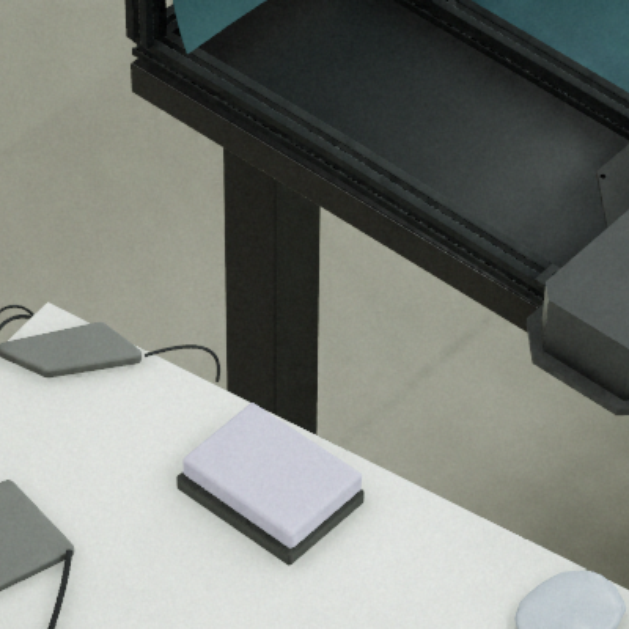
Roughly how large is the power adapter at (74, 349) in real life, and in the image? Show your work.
Actual size: about 7.7 cm
Edges: (8, 360), (129, 341)
Size in the image = sqrt((129 - 8)^2 + (360 - 341)^2) = 122 px
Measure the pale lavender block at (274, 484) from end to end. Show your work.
Actual size: about 9.5 cm
Edges: (207, 438), (335, 526)
Size in the image = sqrt((335 - 207)^2 + (526 - 438)^2) = 155 px
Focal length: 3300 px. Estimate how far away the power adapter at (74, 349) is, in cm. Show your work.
Distance = focal length * actual size / size in the image = 3300 * 7.7 / 122 = 208.3 cm
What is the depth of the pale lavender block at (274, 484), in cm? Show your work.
Distance = focal length * actual size / size in the image = 3300 * 9.5 / 155 = 202.3 cm
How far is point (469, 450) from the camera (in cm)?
297.0
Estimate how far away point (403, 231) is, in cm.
213.7
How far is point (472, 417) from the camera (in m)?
2.998
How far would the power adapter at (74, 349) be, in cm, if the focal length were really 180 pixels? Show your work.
Distance = focal length * actual size / size in the image = 180 * 7.7 / 122 = 11.4 cm
